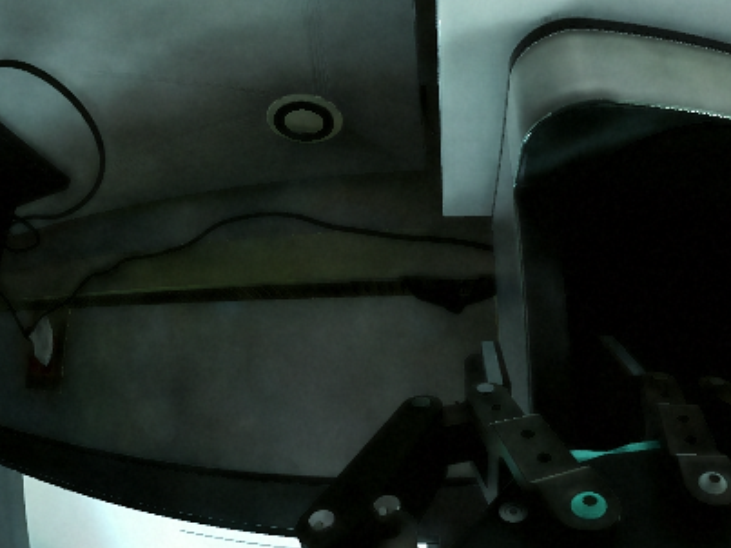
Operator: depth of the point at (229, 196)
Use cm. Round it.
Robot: 57 centimeters
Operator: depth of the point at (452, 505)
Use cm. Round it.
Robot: 37 centimeters
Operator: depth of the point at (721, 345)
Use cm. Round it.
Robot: 20 centimeters
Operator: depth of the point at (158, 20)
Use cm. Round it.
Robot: 27 centimeters
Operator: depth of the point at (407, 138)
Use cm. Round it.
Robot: 43 centimeters
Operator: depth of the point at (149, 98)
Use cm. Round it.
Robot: 36 centimeters
